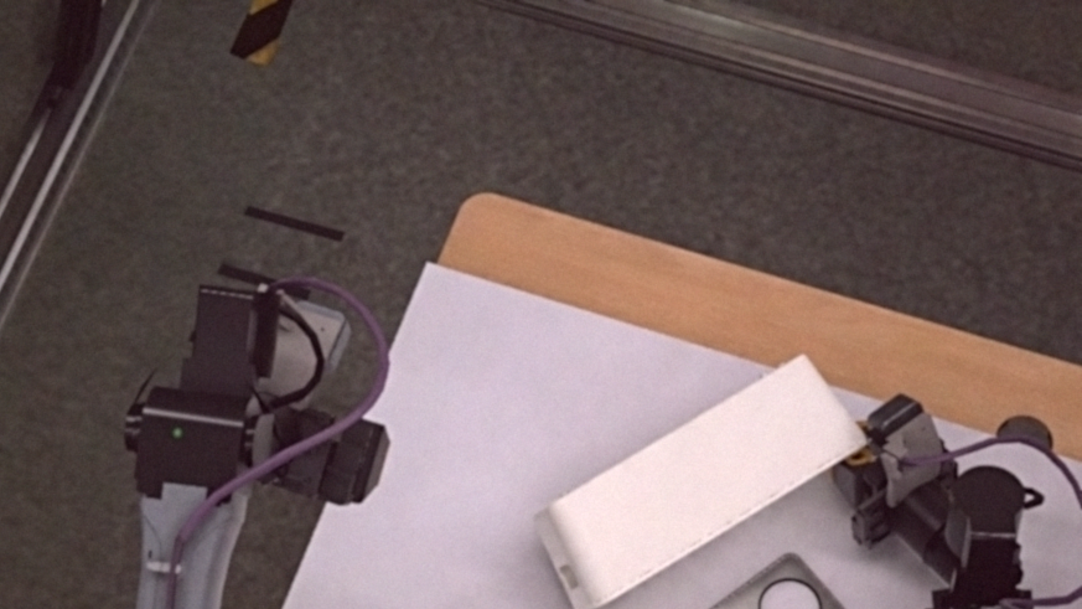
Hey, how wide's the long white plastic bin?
Roughly 9cm.
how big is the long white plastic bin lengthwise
Around 27cm, longest side.
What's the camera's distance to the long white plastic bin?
About 203cm.
